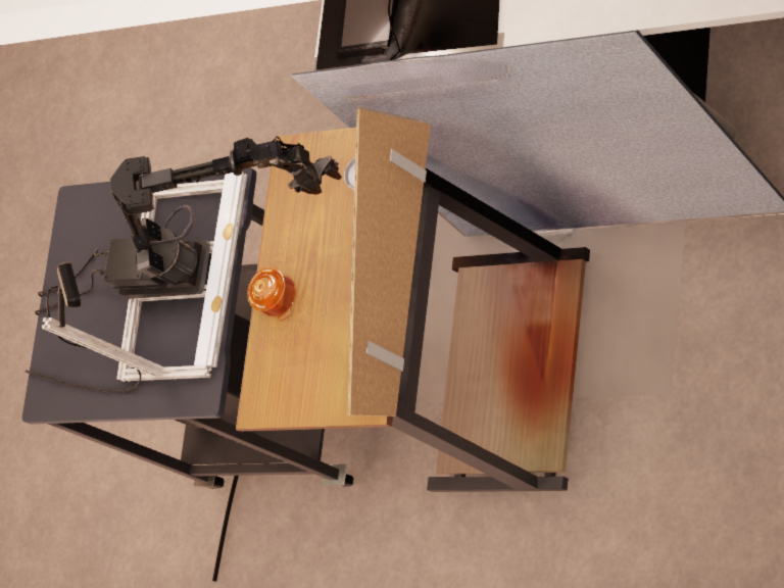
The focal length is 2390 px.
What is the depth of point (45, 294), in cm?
499.2
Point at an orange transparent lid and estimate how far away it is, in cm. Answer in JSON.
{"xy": [263, 283], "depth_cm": 454.4}
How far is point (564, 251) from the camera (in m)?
5.093
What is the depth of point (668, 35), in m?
4.907
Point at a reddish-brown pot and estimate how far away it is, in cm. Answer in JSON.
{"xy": [281, 311], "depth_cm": 457.3}
